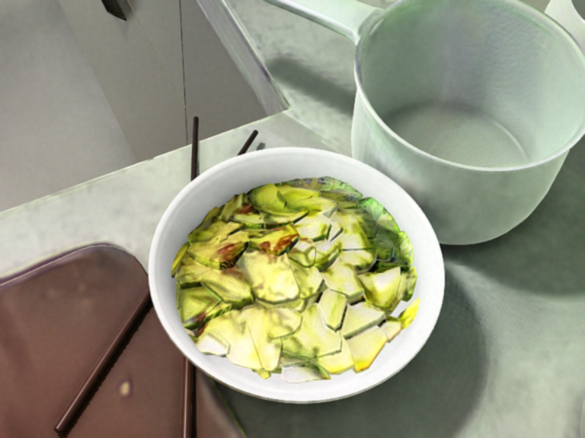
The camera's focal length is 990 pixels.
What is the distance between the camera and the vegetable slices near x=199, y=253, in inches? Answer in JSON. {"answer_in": 23.3}
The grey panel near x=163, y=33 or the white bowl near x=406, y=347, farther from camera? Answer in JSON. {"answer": "grey panel"}
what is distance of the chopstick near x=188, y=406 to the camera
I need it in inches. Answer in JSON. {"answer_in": 22.8}
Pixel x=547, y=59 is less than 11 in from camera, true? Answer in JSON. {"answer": false}
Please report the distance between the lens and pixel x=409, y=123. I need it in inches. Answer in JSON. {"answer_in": 28.5}
